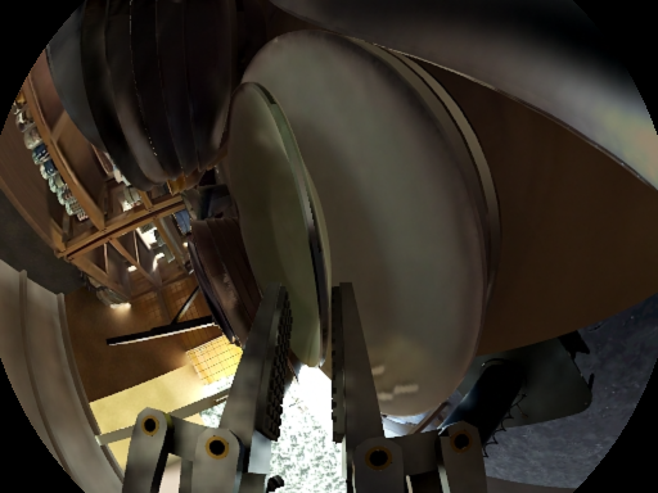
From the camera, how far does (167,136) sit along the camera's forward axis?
0.105 m

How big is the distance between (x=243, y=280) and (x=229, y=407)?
0.207m

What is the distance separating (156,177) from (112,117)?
2.50 inches

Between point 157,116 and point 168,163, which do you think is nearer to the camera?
point 157,116

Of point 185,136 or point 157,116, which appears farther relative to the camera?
point 185,136

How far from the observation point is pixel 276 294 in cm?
8.4

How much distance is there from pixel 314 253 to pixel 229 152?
98 mm

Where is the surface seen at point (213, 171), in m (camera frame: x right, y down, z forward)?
(-0.273, -0.178, 0.503)

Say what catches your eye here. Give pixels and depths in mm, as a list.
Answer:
- bowl (224, 286): 225 mm
- green plate (284, 225): 126 mm

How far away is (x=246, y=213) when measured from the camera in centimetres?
15.1

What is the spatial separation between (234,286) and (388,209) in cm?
21.6

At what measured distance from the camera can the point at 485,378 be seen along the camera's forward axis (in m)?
0.546

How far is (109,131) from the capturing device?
7.4 cm

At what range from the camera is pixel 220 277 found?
0.737 ft

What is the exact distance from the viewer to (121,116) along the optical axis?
0.238 feet

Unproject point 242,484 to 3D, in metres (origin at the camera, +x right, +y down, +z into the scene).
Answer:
(-0.027, 0.075, 0.045)

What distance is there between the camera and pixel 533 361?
1.487 feet

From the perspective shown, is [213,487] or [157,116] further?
[157,116]
